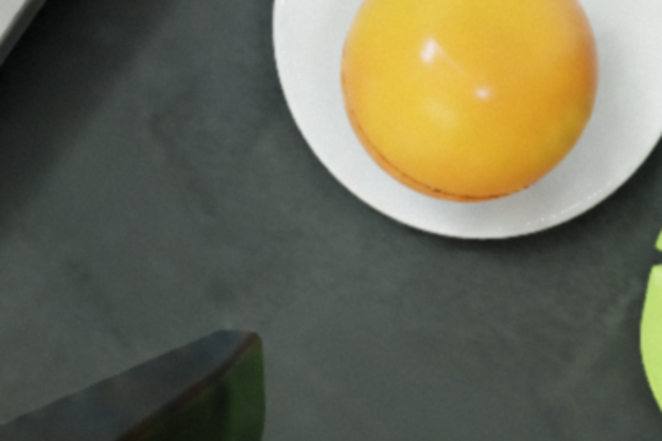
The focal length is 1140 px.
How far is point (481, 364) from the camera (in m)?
0.299
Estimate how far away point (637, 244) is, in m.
0.290
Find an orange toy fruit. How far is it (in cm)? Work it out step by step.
Location: (497, 63)
Edge pixels: (357, 9), (586, 124)
Size in pixels = √((586 - 357)² + (124 - 9)²) = 256 px
True size ≈ 5.4 cm
Distance from the camera = focal length × true size / size in pixels = 1140 × 5.4 / 256 = 24.0 cm
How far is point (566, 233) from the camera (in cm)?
29.1
